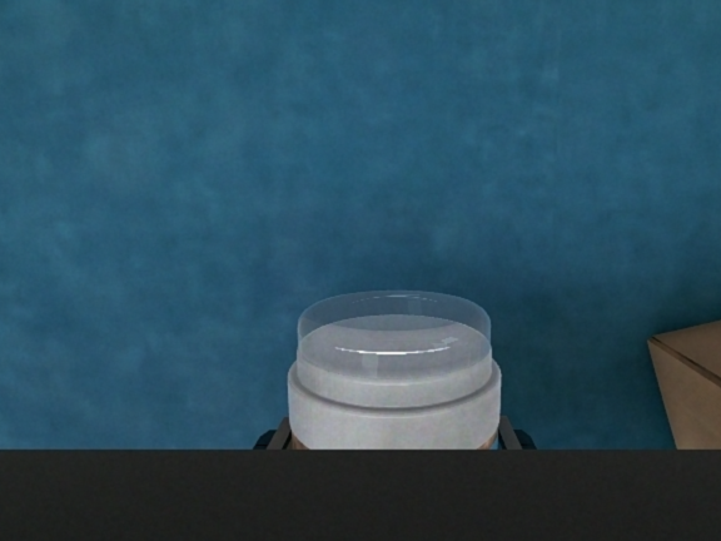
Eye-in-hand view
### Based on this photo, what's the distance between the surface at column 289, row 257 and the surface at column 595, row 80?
~19.8 cm

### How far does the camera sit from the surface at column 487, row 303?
~26.8 cm

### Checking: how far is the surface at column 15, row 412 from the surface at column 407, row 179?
~28.2 cm

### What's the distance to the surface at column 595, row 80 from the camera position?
~24.2 cm

